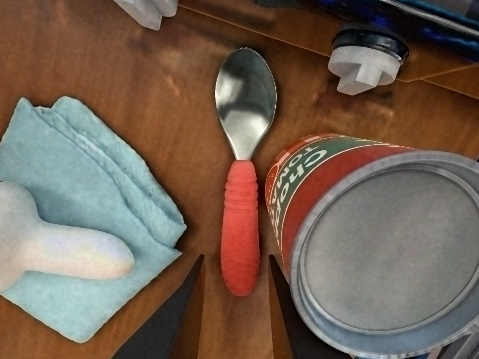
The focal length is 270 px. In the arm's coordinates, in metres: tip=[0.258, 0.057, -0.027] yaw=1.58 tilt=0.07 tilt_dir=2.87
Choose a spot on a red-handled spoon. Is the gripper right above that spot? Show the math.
Red-handled spoon: pixel (256, 87)
Spot straight below the gripper: (236, 257)
Error right in the image: about 0.011 m
Error up in the image: about 0.098 m
Image right, in the arm's axes = (cos(yaw), sin(yaw)) = (cos(1.58), sin(1.58)) = (-0.009, 1.000)
Image up, in the arm's axes = (-sin(yaw), cos(yaw)) = (-1.000, -0.009)
Move = error right * image right + error up * image up = 0.011 * (-0.009, 1.000) + 0.098 * (-1.000, -0.009) = (-0.098, 0.010) m
New position = tip + move = (0.258, 0.057) + (-0.098, 0.010) = (0.160, 0.067) m
Distance to move = sqrt((-0.098)^2 + 0.010^2) = 0.099 m
Lined up (within 0.02 m)? 0.099 >= 0.02, so no
